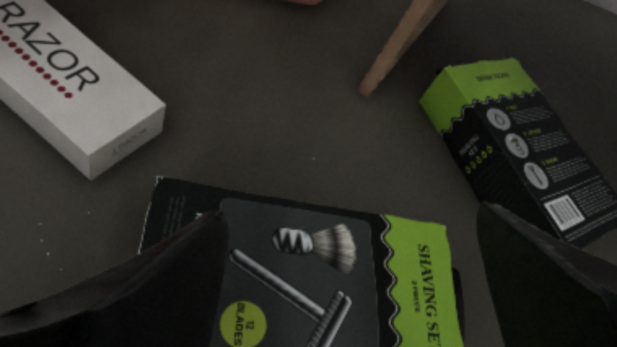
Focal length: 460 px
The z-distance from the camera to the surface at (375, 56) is 0.443 meters.
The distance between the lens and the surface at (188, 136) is 0.335 meters.
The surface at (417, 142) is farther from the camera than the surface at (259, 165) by 0.062 meters.
